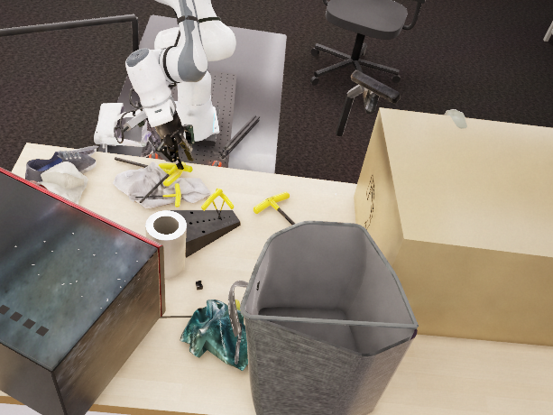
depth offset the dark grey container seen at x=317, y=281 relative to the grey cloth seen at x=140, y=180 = -0.9 ft
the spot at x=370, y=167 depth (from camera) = 5.5 ft
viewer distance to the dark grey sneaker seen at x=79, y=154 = 5.7 ft
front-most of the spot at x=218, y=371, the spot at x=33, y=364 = the spot at x=33, y=364
